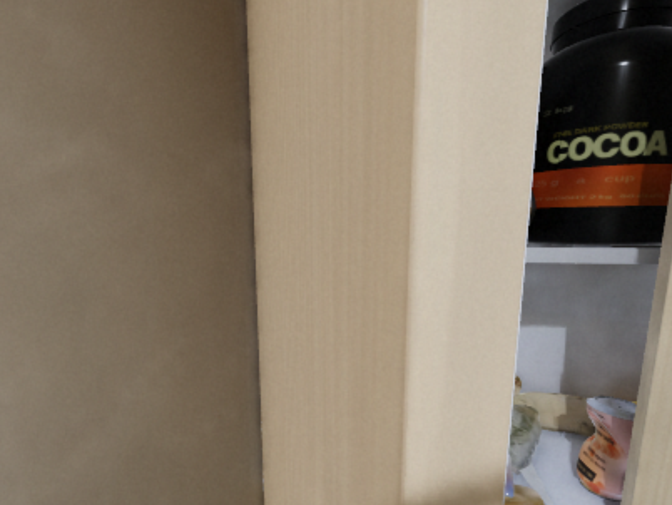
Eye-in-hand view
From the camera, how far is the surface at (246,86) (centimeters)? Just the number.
43.5
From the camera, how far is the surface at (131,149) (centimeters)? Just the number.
24.1
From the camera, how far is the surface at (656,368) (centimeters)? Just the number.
37.8
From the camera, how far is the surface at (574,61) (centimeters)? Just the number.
48.3
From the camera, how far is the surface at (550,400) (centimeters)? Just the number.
63.4
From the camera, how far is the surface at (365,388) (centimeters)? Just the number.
7.2
